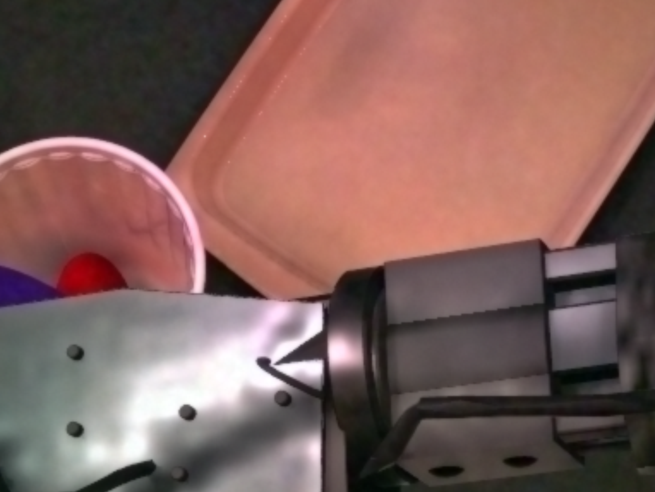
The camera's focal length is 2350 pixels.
The range from the camera to pixel 501,143 is 0.921 metres.
The range from the camera to pixel 117,388 is 0.502 metres.
The range from the camera to pixel 199,432 is 0.492 metres.
